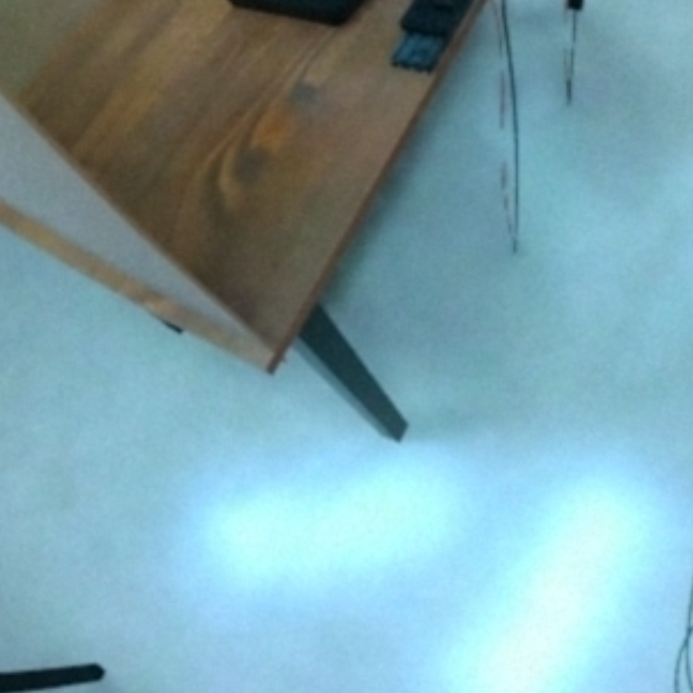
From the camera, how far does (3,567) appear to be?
1.47 m

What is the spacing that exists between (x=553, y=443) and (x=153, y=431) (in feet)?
3.22

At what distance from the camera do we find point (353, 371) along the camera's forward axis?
35.36 inches

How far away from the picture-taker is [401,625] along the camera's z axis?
1.20m

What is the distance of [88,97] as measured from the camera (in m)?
0.92

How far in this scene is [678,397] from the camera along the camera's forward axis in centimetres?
120.0

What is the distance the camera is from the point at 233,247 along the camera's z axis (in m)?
0.72

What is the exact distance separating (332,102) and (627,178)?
99.2 cm

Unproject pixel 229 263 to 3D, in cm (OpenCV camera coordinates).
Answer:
(-14.4, -10.0, 71.5)

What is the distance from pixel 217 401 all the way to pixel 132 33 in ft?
2.95

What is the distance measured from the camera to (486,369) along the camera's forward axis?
1.34m

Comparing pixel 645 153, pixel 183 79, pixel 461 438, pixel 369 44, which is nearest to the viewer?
pixel 369 44

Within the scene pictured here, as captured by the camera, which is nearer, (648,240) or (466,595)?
(466,595)

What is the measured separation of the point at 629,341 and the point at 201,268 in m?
1.00

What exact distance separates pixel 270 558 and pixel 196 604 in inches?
8.71

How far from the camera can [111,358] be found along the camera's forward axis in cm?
161.6

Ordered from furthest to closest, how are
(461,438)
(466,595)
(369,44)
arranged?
(461,438)
(466,595)
(369,44)

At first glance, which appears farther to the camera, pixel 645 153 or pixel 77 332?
pixel 77 332

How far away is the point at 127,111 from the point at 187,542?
999 mm

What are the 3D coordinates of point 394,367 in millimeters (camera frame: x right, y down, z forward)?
(113, 49, 1404)

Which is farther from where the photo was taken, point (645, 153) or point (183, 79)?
point (645, 153)

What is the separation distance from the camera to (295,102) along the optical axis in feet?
2.56

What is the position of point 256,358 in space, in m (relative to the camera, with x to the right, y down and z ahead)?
(-0.099, 0.014, 0.662)
